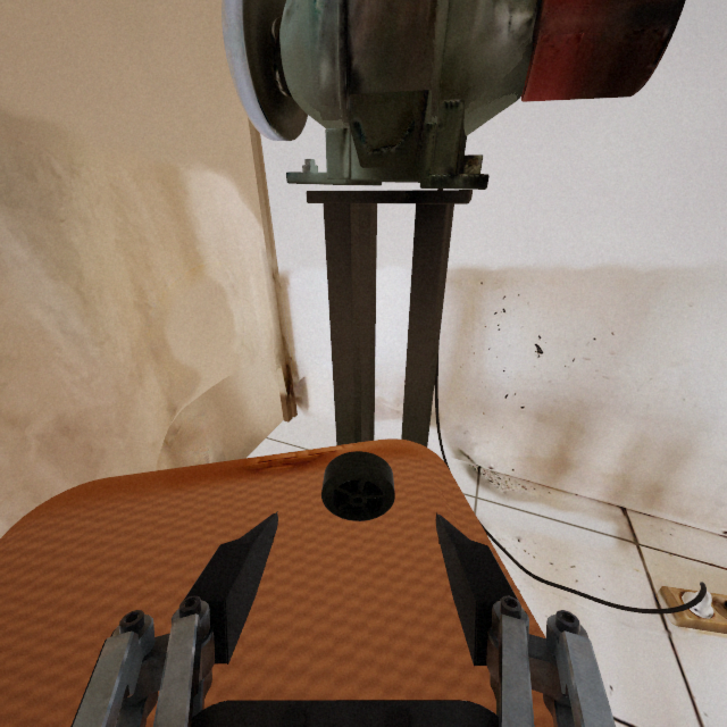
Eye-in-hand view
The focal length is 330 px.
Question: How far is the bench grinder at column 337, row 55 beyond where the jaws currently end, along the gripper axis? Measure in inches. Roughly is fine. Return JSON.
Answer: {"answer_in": 6}

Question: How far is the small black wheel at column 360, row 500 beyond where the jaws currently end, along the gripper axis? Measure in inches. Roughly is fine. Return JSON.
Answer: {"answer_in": 1}

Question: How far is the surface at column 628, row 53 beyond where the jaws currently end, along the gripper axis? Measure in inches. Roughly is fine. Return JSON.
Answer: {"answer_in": 4}

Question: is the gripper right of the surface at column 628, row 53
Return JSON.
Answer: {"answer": false}

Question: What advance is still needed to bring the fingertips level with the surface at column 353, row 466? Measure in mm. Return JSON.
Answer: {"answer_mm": 18}

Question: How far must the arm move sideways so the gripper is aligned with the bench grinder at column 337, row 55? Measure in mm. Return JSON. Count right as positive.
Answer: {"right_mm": -17}

